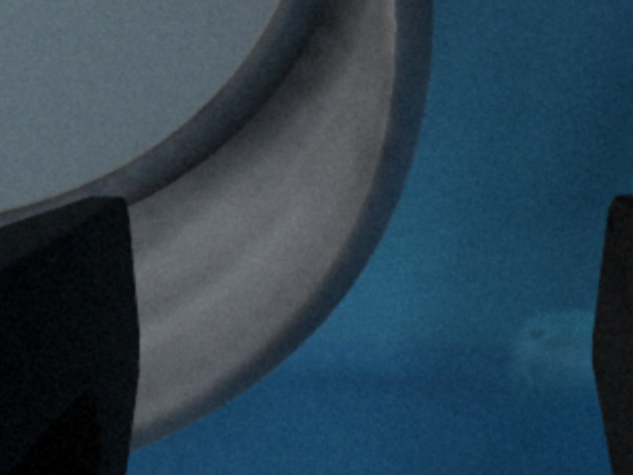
Tell me how much more distant pixel 466,310 is than pixel 185,378. 49 millimetres
Tell me how much more distant pixel 478,354 is than pixel 348,108. 73 millimetres
Tell me how much more distant pixel 324,350 is than pixel 294,118. 54 millimetres
So how far is pixel 478,354 from pixel 466,310? 11 millimetres
